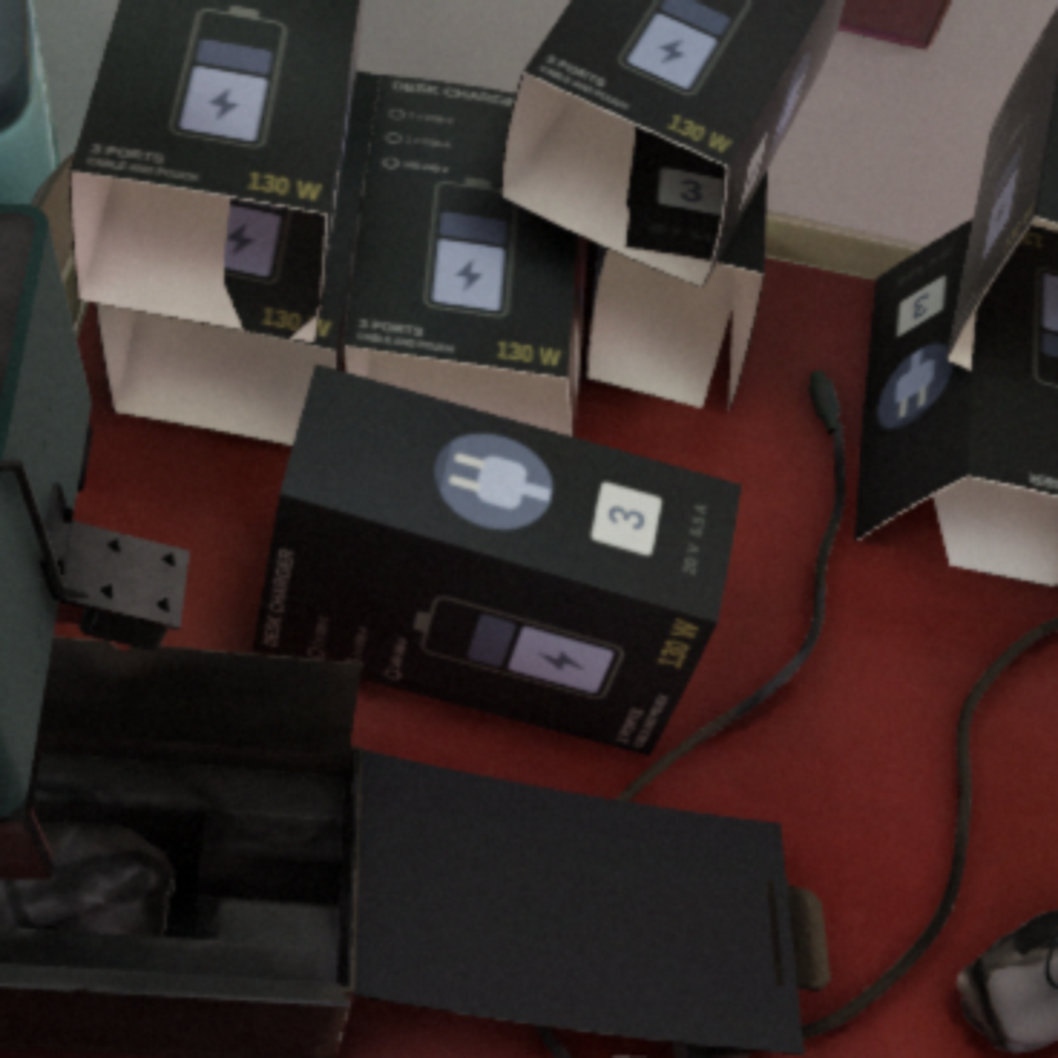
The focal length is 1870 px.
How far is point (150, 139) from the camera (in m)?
0.76
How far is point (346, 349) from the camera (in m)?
0.83
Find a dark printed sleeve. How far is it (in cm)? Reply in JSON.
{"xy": [369, 553], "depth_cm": 74.3}
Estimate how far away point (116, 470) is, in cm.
84.7
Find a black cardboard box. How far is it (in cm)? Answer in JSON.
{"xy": [291, 846], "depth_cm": 70.2}
